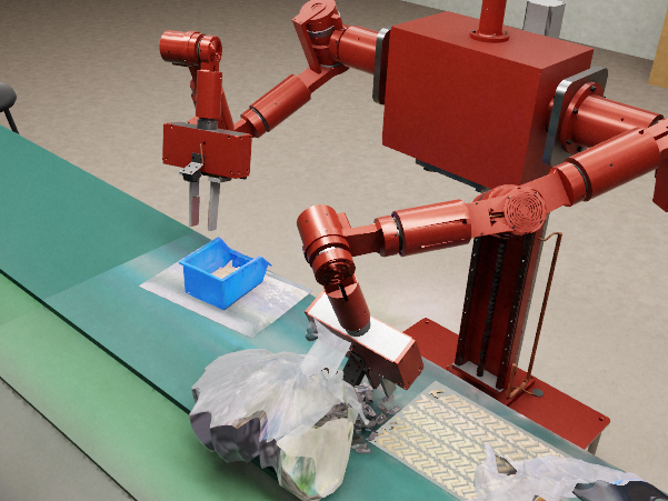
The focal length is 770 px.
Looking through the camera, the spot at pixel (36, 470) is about 1.07 metres away.
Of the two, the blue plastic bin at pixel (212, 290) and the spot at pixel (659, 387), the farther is the spot at pixel (659, 387).
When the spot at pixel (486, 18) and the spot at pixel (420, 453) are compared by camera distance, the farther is the spot at pixel (486, 18).
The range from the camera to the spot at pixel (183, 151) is 1.37 metres.
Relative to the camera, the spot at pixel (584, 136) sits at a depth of 1.22 metres.
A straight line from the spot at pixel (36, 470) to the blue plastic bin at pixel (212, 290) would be 0.42 metres long.
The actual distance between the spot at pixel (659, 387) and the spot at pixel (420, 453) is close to 1.52 metres.
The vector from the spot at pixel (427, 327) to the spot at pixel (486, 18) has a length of 1.03 metres.
